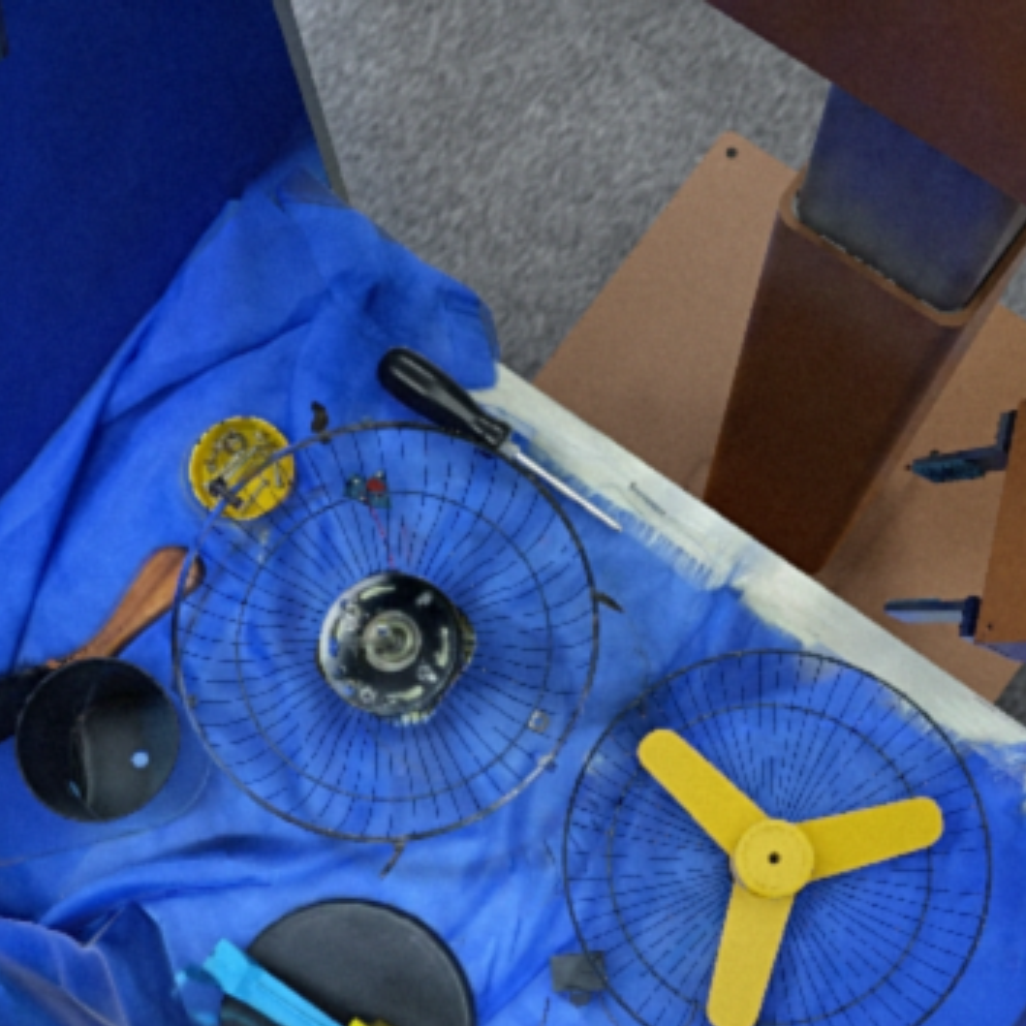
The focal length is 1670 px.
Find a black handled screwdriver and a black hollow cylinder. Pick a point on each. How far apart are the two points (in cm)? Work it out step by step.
Black handled screwdriver: at (431, 385), depth ≈ 117.6 cm
Black hollow cylinder: at (94, 754), depth ≈ 117.6 cm
Gap in the image plane ≈ 35.3 cm
Depth gap = 117.6 − 117.6 = 0.0 cm
Total distance = √(gap in the image plane² + depth gap²) = √(35.3² + 0.0²) = 35.3 cm
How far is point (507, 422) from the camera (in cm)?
118.4
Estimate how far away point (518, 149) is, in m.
2.03
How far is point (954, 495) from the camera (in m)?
1.66
